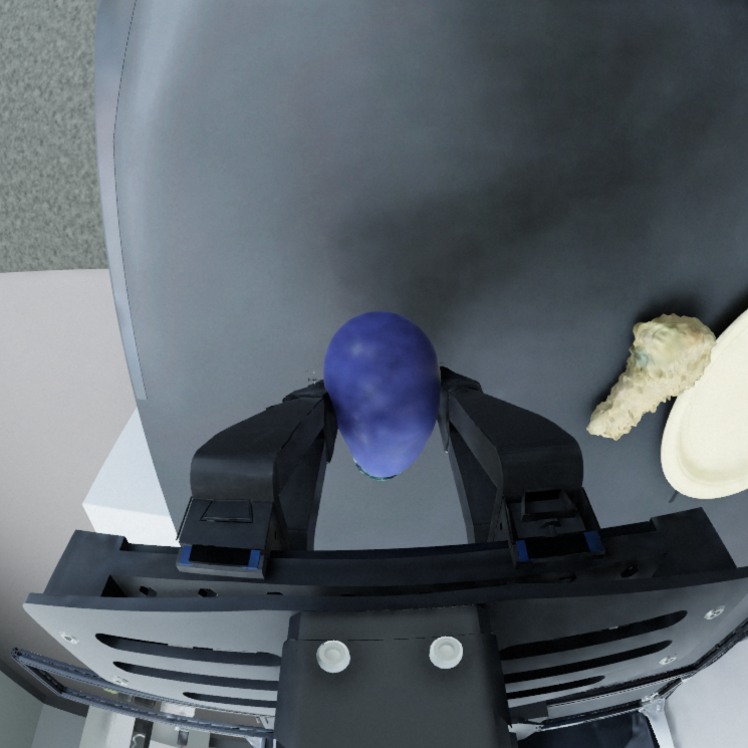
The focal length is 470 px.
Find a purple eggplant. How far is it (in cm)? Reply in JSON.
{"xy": [396, 355], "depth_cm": 13.5}
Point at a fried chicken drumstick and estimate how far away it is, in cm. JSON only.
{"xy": [686, 357], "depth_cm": 19.3}
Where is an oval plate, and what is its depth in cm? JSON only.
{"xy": [721, 433], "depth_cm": 26.8}
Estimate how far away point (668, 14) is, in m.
0.131
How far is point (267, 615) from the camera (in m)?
0.061
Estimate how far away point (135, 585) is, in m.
0.082
